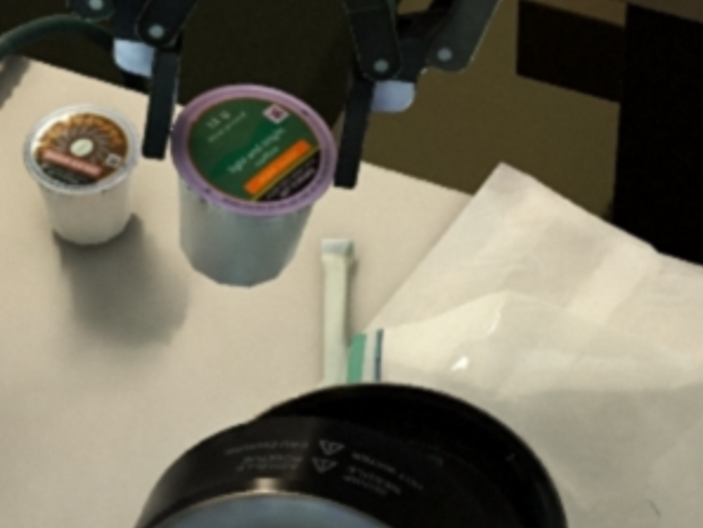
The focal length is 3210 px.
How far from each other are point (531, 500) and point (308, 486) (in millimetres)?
164

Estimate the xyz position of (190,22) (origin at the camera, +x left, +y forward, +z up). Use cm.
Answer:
(13.1, 262.4, 19.7)

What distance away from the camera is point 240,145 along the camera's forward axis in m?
0.961

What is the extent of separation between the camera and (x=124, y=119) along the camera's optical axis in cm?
139.2

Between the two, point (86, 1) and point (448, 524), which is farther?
point (86, 1)

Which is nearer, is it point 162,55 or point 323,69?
point 162,55

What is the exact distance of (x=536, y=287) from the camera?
1384 millimetres

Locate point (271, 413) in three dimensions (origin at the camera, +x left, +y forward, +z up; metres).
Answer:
(0.025, 0.998, -0.046)

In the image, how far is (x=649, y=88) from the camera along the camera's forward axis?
182.5 centimetres

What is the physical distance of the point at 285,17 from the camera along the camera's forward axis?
262.6cm

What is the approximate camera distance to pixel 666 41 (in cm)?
178.8

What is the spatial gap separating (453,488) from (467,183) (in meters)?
1.683

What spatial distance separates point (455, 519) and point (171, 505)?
0.247 feet

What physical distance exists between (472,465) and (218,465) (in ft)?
0.527

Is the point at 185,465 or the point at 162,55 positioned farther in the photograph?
the point at 162,55

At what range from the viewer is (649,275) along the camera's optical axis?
138.6 cm

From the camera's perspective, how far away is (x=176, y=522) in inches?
33.42

